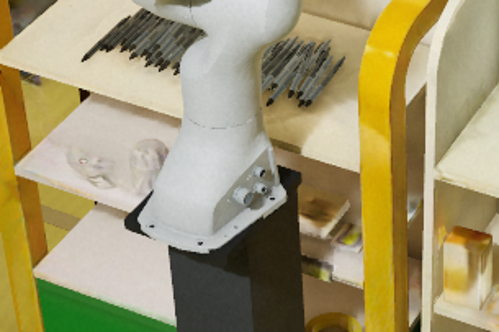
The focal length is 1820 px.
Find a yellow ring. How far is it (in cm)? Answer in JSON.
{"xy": [352, 323], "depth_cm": 304.2}
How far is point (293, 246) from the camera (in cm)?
272.1
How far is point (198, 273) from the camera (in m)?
2.66
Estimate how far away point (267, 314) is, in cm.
270.0
